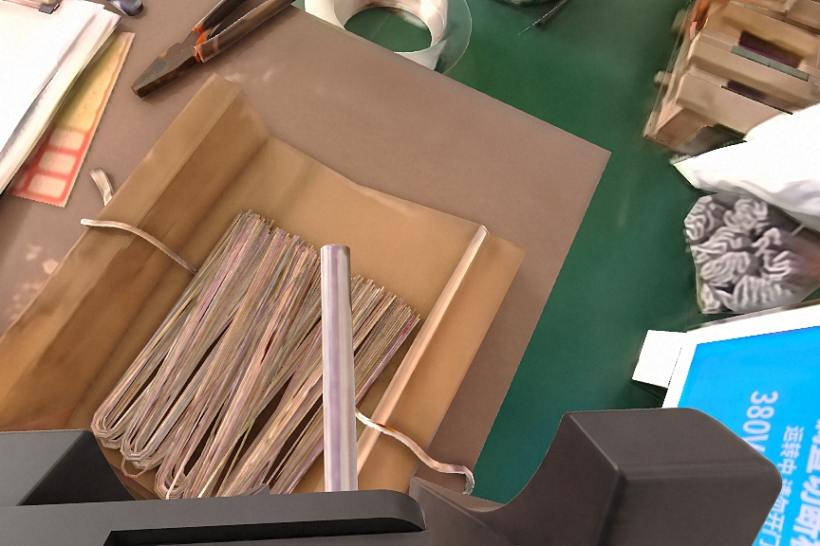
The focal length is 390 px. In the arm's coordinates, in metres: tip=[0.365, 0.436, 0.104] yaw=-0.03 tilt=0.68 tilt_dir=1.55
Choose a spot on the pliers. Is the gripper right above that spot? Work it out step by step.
Pliers: pixel (182, 58)
Where the gripper would land: (341, 471)
Error right in the picture: about -0.147 m
Error up in the picture: about 0.353 m
Picture right, in the arm's axes = (cos(yaw), sin(yaw)) = (cos(-0.03), sin(-0.03)) = (1.000, -0.030)
Picture up, in the arm's axes = (-sin(yaw), cos(yaw)) = (0.030, 1.000)
Move = error right * picture right + error up * picture up = -0.147 * (1.000, -0.030) + 0.353 * (0.030, 1.000) = (-0.136, 0.357) m
New position = tip + move = (0.365, 0.436) + (-0.136, 0.357) = (0.229, 0.793) m
Distance to move = sqrt((-0.136)^2 + 0.357^2) = 0.382 m
Lined up (within 0.02 m)? 0.382 >= 0.02, so no
